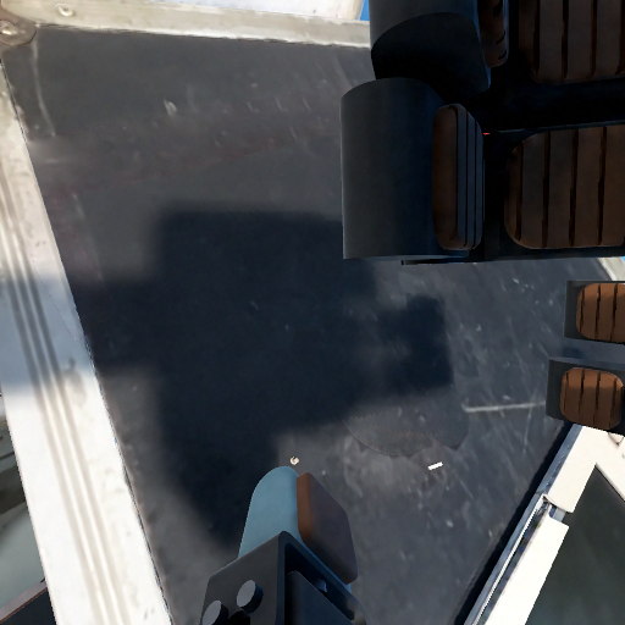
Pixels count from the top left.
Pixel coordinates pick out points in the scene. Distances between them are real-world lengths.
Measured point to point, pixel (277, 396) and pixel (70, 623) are 11.5 centimeters apart.
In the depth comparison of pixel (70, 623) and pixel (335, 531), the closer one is pixel (335, 531).
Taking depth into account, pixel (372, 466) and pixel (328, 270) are 11.6 centimeters apart.
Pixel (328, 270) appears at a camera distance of 23.4 centimeters.
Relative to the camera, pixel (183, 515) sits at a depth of 16.1 centimeters.
